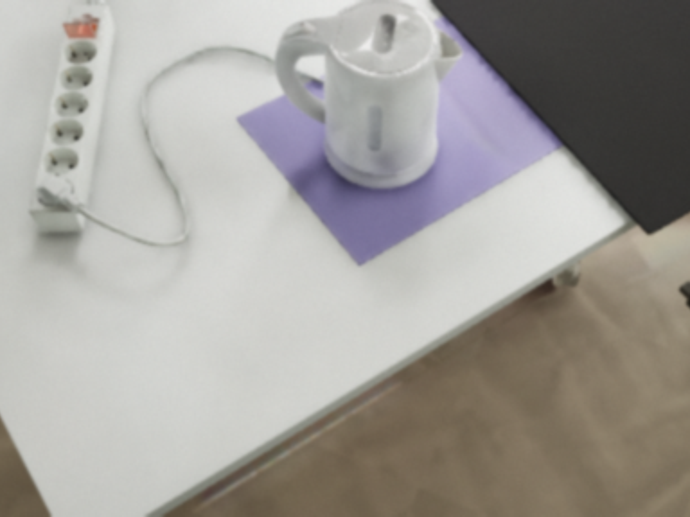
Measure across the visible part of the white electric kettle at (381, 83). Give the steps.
Physical size ≈ 19.0 cm
Edge pixels: (315, 17), (434, 137)
Size in the image = √((434 - 315)² + (137 - 17)²) = 169 px
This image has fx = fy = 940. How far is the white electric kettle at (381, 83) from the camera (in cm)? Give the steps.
Distance = focal length × physical size / size in the image = 940 × 19.0 / 169 = 105.7 cm
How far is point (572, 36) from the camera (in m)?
1.258
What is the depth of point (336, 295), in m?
1.029
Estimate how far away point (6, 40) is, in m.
1.196
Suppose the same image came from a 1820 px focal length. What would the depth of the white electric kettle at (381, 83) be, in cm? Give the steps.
Distance = focal length × physical size / size in the image = 1820 × 19.0 / 169 = 204.6 cm
